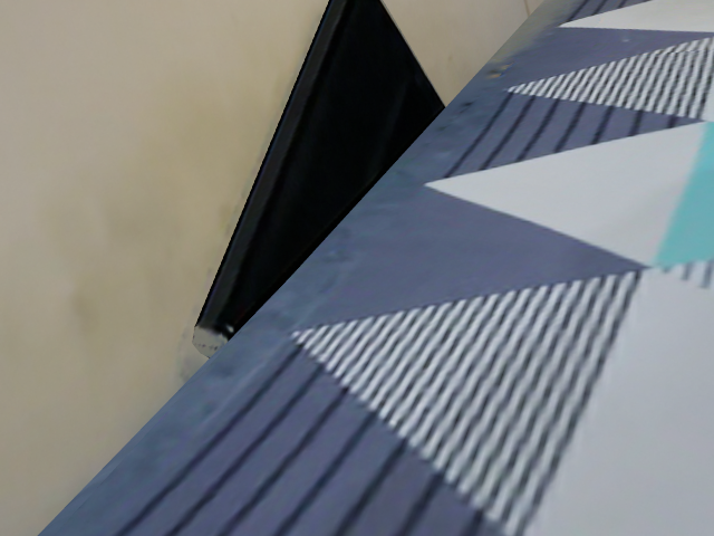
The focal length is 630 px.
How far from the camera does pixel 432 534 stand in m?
0.21

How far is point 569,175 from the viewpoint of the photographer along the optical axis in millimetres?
377

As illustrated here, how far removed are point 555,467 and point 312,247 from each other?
1.003 feet

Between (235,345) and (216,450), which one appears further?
(235,345)

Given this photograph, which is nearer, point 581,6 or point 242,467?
point 242,467

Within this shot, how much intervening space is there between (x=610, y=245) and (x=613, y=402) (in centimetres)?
10.3

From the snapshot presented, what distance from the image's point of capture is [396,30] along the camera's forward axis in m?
0.57

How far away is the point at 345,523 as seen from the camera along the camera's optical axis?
0.735 feet

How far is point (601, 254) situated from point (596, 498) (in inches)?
5.43

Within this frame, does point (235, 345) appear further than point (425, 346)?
Yes

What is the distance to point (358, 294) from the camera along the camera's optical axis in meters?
0.34

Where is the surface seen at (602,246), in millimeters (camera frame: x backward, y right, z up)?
(-313, 122, 11)

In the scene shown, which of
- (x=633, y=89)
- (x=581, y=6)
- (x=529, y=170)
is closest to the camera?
(x=529, y=170)

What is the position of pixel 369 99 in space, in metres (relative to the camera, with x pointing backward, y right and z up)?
(-0.544, 0.011, 0.145)

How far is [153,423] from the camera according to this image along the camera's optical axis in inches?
14.56

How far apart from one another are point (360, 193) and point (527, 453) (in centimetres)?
34.7

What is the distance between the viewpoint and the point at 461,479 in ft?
0.74

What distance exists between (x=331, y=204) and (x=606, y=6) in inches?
14.09

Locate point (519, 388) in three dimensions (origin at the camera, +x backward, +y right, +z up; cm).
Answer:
(-25.3, 6.5, -4.8)

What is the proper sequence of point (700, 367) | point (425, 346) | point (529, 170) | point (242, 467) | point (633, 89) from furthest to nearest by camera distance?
point (633, 89) → point (529, 170) → point (425, 346) → point (242, 467) → point (700, 367)

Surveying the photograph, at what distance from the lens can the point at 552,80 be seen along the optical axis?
0.51 meters

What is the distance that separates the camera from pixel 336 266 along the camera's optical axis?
0.36 meters

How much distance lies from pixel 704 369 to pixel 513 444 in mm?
78
